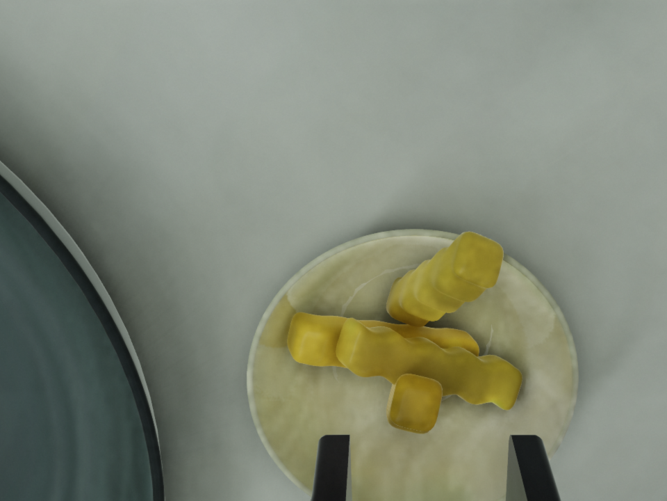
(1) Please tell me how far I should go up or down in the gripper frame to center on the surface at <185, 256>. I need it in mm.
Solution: up by 19
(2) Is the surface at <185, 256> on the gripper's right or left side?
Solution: left
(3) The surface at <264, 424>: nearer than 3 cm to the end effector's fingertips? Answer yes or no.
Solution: no
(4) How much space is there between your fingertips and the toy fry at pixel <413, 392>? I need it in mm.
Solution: 29
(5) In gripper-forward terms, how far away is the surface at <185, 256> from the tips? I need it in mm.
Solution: 80
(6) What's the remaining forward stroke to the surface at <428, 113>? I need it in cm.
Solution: 8.1
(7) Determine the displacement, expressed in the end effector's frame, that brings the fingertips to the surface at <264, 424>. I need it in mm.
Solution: left by 40, then down by 13, then forward by 44
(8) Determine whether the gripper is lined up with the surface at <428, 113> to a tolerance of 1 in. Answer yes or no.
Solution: no
